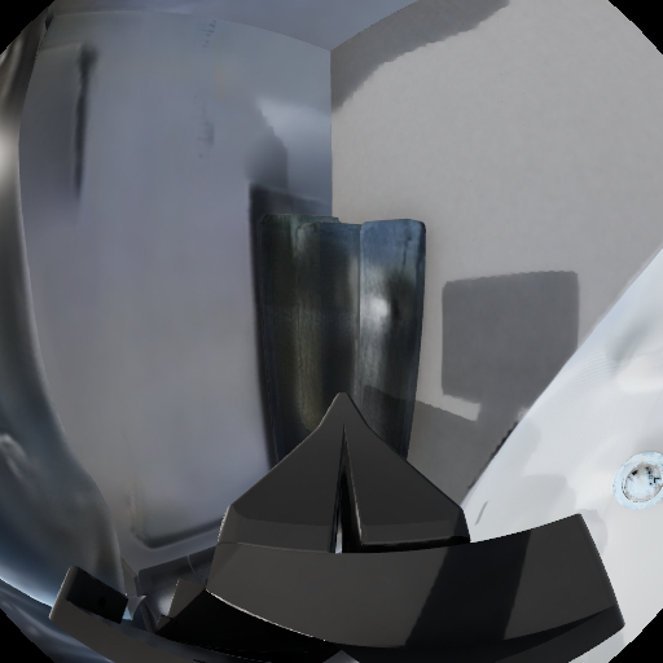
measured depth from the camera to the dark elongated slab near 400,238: 0.108 m.
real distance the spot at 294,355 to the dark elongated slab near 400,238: 0.075 m.
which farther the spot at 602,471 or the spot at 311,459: The spot at 602,471.
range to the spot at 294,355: 0.145 m.
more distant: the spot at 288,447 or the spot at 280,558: The spot at 288,447.
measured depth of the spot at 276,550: 0.037 m.
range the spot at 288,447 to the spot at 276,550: 0.123 m.
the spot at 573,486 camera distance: 0.167 m.
